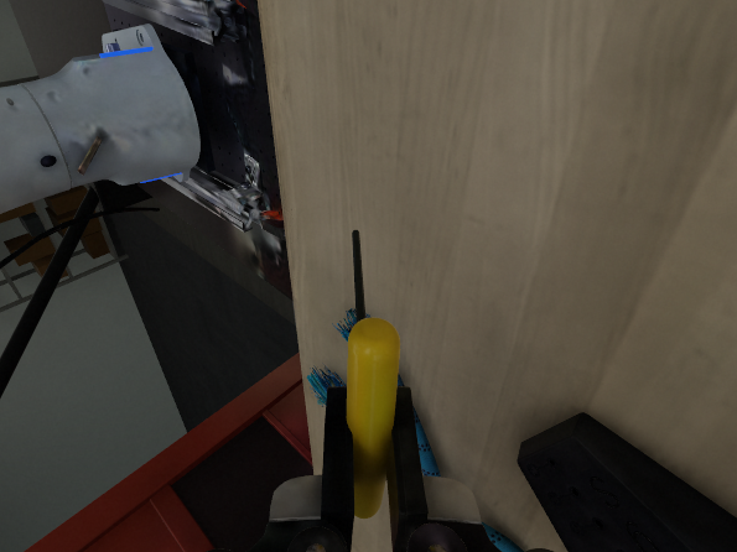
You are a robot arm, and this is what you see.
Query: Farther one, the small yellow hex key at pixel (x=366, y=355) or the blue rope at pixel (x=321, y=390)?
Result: blue rope
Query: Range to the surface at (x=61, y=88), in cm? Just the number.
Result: 43.0
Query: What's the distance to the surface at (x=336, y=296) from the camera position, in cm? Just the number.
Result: 33.9
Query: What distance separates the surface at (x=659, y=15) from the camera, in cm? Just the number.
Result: 14.0
